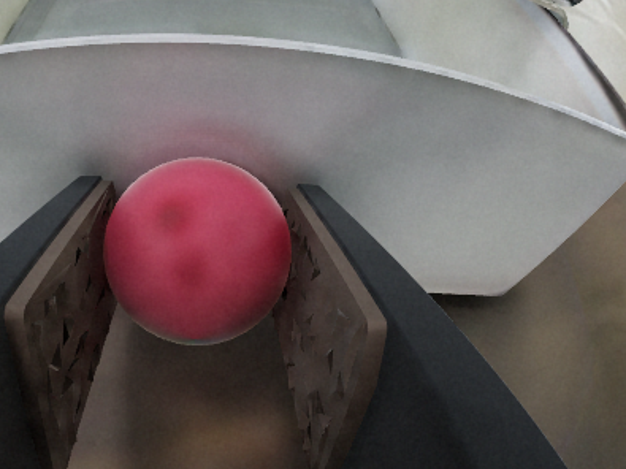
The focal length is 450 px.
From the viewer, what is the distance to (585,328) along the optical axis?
14.5cm

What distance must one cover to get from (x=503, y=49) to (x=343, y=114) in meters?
0.089

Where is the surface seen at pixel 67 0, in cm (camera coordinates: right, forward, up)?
(-10.5, 17.0, 11.6)

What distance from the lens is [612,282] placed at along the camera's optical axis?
163 millimetres

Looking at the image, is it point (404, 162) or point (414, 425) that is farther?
point (404, 162)

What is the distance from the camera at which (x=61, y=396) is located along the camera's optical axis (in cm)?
4.1

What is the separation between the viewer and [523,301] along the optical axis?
5.58 inches

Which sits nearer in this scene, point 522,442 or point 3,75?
point 522,442

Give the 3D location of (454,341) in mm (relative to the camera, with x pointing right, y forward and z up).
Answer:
(13, 38, -9)

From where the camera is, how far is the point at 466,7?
5.52 inches

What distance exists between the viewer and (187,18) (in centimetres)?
17.3

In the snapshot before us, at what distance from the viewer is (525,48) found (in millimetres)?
115

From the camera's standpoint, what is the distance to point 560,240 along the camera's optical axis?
0.344 feet

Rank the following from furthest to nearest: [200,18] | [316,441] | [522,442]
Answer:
1. [200,18]
2. [316,441]
3. [522,442]

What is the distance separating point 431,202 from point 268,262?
4.2 cm

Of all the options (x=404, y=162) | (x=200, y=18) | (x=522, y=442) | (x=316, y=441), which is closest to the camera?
(x=522, y=442)

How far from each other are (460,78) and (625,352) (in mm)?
145

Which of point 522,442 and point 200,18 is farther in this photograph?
point 200,18

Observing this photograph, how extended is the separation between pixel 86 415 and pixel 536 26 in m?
0.156

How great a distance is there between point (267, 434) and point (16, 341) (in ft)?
0.254

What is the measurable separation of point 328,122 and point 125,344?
72 millimetres

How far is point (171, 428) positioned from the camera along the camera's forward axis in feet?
0.303

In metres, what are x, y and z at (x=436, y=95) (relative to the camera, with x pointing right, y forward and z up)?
(0.020, 0.067, 0.022)
